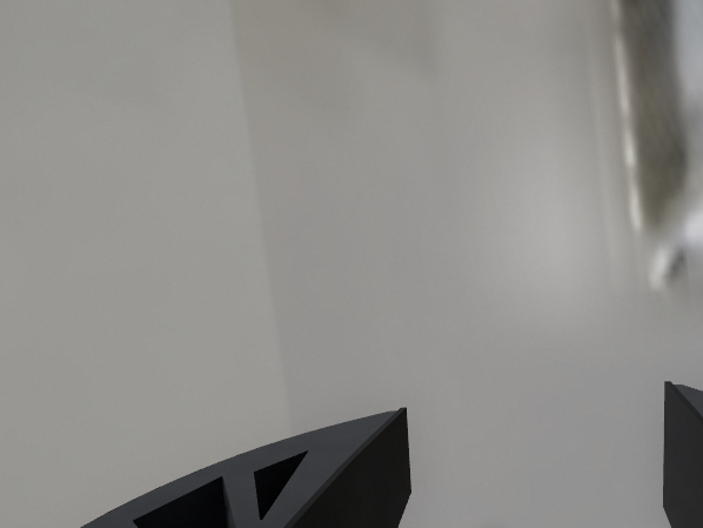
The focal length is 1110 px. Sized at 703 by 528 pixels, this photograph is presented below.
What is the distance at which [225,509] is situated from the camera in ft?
0.349

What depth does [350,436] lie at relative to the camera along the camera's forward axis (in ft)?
0.380

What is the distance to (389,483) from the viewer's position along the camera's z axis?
120 mm

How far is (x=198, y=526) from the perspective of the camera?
0.338 feet

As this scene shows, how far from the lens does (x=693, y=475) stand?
0.364 ft

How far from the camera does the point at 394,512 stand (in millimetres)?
122

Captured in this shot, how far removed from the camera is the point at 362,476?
0.110 metres

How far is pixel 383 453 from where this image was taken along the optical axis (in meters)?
0.117

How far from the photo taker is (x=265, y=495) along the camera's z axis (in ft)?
0.354
